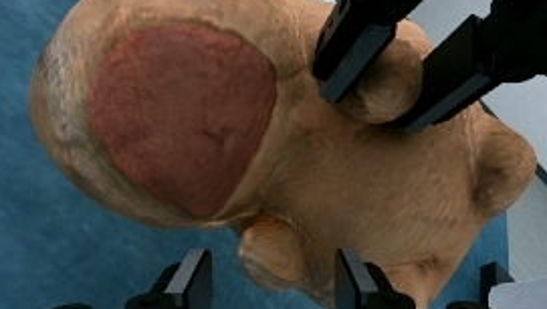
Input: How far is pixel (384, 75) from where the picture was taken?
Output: around 13.3 centimetres
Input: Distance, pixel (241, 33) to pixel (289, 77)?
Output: around 2.9 centimetres
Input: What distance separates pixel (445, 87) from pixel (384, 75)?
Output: around 1.8 centimetres
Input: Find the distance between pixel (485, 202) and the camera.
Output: around 17.4 centimetres
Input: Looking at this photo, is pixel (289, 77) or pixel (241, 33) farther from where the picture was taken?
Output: pixel (289, 77)
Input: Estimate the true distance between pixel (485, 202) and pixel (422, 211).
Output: around 3.1 centimetres
